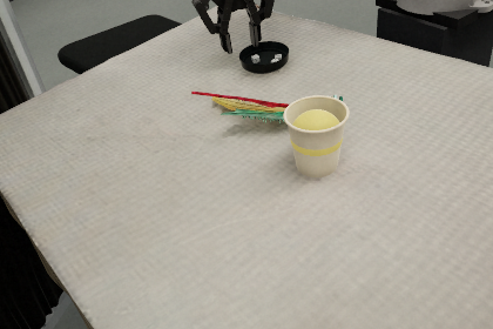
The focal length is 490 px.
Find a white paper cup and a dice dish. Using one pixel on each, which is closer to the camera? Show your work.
White paper cup: at (316, 140), depth ≈ 53.9 cm
Dice dish: at (268, 54), depth ≈ 83.4 cm
Depths: 53.9 < 83.4
Closer to the camera: white paper cup
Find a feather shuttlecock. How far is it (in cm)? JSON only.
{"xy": [230, 103], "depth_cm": 72.7}
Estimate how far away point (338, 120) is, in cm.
57.4
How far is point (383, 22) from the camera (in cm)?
90.1
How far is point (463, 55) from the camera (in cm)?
85.2
